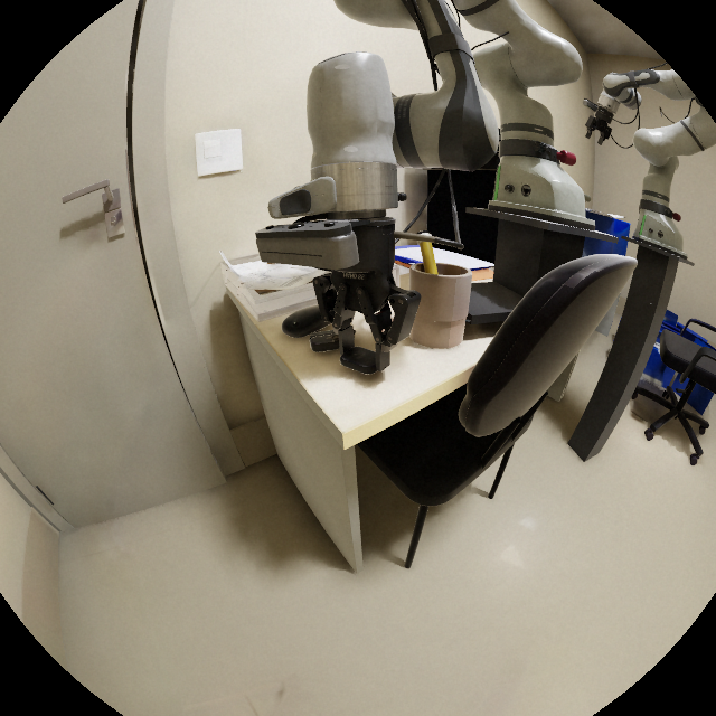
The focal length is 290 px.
Operator: dist the black office chair at (679, 351) to the black key fob at (366, 357)? Tell me briefly.
Robot: About 66.8 in apart.
Operator: the camera and the black key fob at (366, 357) more than 6 in apart?
Robot: Yes
Operator: how far away is the spot at pixel (319, 30) from the camera in this shot
Tell me briefly.
Robot: Estimated at 20.5 in.
Operator: What is the distance between the camera and the black office chair at (679, 351)? Tell me briefly.
Robot: It's 33.5 in away.
Operator: Checking: how far is the spot at pixel (538, 442) from my camera right now? Tell me briefly.
Robot: About 44.9 in from the camera.
